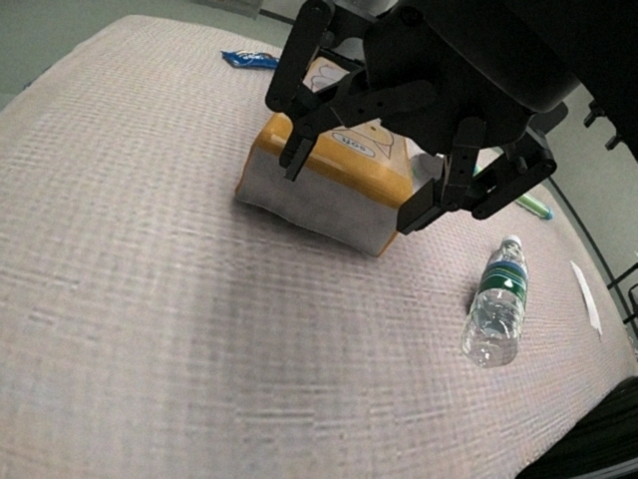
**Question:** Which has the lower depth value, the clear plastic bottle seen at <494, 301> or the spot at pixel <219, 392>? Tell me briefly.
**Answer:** the spot at pixel <219, 392>

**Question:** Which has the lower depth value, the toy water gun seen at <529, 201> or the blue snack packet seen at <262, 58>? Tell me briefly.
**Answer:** the blue snack packet

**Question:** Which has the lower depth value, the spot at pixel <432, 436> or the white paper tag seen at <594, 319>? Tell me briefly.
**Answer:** the spot at pixel <432, 436>

